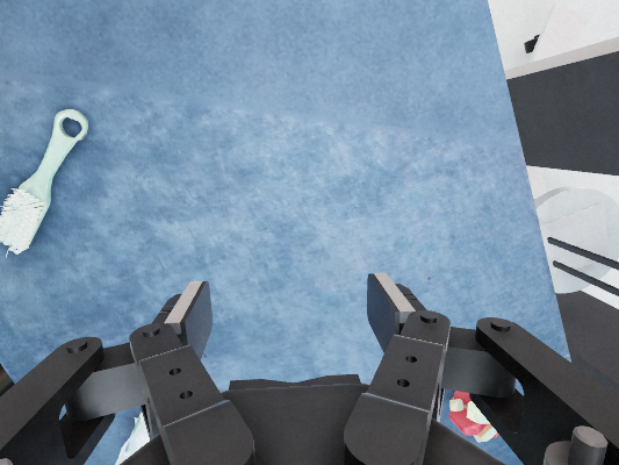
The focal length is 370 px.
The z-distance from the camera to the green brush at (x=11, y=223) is 360 millimetres.
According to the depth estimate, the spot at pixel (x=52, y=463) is 80 millimetres from the camera.
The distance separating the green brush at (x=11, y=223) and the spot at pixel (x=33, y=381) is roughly 364 millimetres.
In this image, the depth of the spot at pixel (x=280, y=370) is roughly 441 millimetres.
